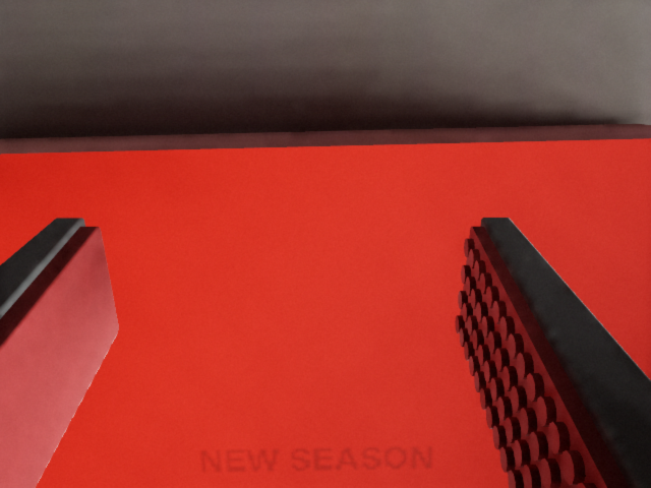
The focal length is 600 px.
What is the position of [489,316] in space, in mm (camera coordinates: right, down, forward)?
(24, 11, 88)

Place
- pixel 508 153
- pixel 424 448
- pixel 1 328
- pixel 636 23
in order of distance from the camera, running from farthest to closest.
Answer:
pixel 636 23, pixel 424 448, pixel 508 153, pixel 1 328

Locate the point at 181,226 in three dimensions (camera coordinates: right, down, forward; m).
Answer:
(-0.041, -0.005, 0.172)

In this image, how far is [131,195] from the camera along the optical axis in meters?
0.170

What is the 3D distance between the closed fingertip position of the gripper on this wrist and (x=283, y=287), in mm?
69

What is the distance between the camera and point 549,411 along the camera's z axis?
0.063m

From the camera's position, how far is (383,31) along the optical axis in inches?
10.47

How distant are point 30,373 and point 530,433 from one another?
0.204 ft

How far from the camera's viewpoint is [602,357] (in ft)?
0.218

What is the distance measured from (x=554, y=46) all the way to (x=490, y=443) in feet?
0.583

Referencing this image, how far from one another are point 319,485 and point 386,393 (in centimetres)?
3.9

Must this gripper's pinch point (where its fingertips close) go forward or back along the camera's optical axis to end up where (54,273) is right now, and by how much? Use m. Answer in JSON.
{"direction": "back", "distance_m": 0.023}

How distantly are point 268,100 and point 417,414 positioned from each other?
15.7 centimetres

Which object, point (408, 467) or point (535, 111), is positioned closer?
point (408, 467)

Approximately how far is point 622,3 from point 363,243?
182mm

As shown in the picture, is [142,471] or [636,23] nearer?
[142,471]

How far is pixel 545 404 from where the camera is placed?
0.208ft

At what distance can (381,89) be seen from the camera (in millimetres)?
272

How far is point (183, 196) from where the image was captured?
170 millimetres

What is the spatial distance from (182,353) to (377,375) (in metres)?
0.060

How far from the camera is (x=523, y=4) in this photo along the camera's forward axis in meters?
0.263

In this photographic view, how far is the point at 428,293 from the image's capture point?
6.98 inches

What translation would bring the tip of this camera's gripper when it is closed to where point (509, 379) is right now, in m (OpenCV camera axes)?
(0.031, 0.013, -0.032)

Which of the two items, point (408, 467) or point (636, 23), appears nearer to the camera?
point (408, 467)

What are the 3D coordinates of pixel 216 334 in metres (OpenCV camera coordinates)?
(-0.033, 0.027, 0.181)

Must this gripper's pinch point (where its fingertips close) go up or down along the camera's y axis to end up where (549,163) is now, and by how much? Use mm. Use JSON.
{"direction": "up", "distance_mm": 27}

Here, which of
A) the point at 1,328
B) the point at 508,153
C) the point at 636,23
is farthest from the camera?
the point at 636,23
